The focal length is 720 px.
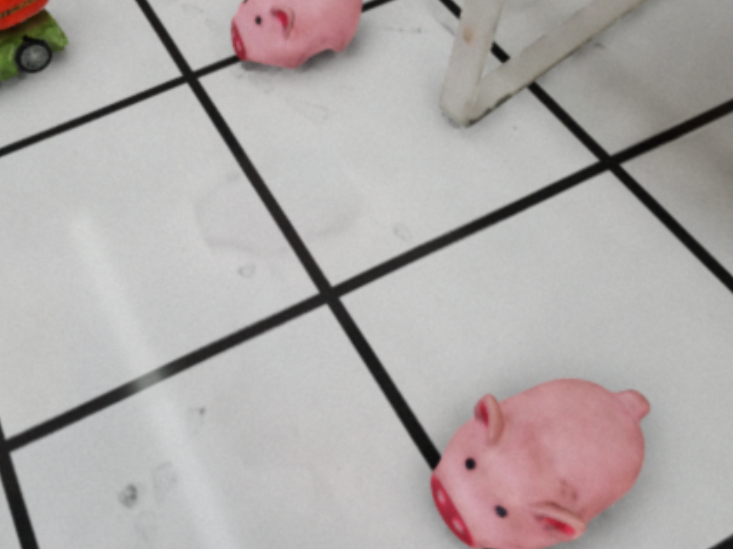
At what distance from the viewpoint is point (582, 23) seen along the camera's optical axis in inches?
10.67

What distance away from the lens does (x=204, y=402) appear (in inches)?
7.51

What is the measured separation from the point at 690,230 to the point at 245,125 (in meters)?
0.138

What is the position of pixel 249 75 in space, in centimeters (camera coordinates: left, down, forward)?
(4.4, -7.1, 25.0)

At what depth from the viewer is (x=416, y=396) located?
198 millimetres

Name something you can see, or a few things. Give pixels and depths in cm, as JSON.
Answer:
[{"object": "pink pig toy", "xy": [570, 442], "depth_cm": 16.9}]

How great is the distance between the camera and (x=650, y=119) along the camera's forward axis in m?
0.254

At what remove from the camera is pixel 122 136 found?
0.761 feet

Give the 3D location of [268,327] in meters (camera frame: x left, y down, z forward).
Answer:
(0.030, 0.015, 0.203)

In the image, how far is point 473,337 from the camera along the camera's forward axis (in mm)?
209

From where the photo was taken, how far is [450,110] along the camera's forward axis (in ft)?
0.790

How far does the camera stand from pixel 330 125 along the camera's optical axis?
9.52 inches
